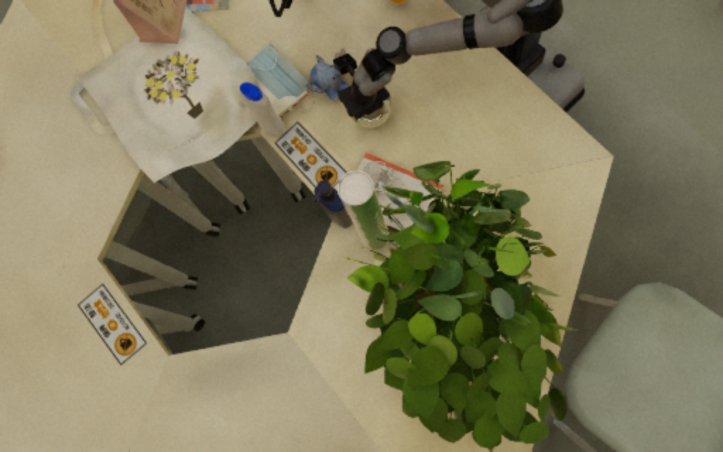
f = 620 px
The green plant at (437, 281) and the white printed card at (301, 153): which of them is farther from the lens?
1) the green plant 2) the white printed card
2
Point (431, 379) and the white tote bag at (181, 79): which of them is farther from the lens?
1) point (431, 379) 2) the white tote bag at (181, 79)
2
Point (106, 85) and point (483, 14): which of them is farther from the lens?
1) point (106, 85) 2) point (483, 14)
1
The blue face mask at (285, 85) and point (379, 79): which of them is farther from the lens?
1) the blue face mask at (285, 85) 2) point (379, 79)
1
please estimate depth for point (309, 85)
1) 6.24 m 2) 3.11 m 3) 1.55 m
3
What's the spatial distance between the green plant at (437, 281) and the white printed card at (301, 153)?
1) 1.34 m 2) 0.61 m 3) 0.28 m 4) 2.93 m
2
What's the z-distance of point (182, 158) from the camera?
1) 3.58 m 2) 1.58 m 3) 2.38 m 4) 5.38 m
2
